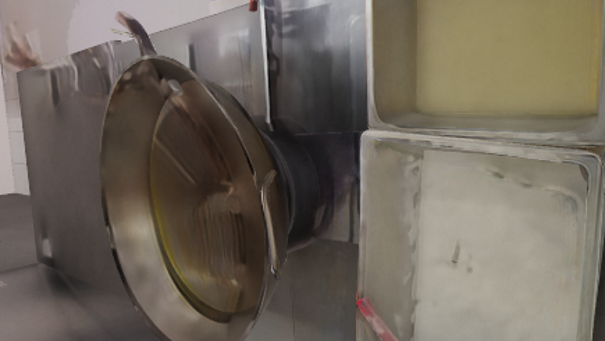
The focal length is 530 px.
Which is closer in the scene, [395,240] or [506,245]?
[506,245]

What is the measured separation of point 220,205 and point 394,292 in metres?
0.33

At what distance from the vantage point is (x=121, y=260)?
1.08 metres

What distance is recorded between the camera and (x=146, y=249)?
110.5 centimetres

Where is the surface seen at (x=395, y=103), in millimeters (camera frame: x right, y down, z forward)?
(140, -101, 808)

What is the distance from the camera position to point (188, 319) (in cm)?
103.0

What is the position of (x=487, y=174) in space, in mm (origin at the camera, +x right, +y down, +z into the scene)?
(273, 6, 802)

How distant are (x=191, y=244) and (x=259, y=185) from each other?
31.4 centimetres

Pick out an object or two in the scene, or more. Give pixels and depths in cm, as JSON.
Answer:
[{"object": "steel tray", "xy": [437, 7], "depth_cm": 79.0}, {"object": "large steel wok", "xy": [220, 266], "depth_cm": 96.5}]

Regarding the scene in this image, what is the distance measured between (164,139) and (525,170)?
657 mm

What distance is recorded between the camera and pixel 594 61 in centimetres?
65.6

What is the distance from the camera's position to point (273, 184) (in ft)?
2.71

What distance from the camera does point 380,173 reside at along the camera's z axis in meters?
0.81

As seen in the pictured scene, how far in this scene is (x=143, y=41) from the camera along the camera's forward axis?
3.716 ft

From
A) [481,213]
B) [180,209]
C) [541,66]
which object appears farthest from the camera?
[180,209]

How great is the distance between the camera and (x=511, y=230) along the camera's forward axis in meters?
0.79

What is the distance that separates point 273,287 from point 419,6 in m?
0.48

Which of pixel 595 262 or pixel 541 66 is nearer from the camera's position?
pixel 595 262
